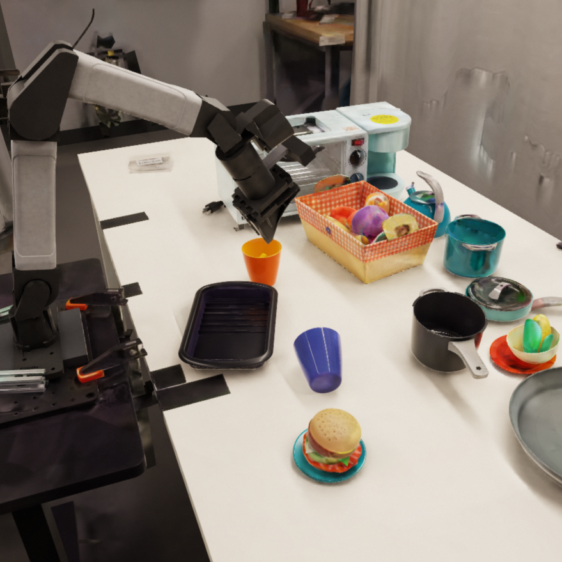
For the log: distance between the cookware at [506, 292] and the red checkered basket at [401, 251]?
8.2 in
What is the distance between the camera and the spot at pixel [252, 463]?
33.3 in
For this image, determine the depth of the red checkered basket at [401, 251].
47.7 in
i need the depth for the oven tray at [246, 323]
44.1 in
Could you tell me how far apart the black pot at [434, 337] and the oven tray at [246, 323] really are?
13.4 in
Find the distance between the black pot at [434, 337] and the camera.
37.4 in
